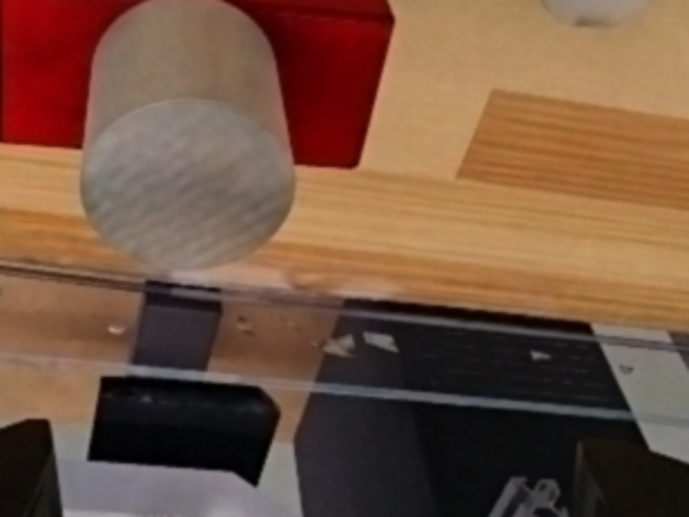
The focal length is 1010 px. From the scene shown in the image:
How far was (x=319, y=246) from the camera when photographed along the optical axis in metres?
0.297

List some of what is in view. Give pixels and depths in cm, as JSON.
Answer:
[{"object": "wooden cylinder", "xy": [172, 59], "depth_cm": 12.9}, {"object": "red arch", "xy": [324, 96], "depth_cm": 15.9}]

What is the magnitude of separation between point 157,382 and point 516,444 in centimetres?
34.9

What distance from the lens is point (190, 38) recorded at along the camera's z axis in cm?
13.3

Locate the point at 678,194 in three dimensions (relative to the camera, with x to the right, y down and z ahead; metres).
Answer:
(0.097, -0.019, 0.303)

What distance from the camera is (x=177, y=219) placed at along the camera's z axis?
13.3 centimetres

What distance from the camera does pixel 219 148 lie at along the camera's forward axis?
0.127 metres

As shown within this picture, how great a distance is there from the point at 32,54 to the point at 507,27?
144mm

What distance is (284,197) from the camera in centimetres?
13.3

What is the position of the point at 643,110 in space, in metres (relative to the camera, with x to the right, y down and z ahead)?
(0.081, -0.041, 0.281)

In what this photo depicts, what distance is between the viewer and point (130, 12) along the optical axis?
142mm

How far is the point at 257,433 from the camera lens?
1.236ft

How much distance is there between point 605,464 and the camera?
106mm
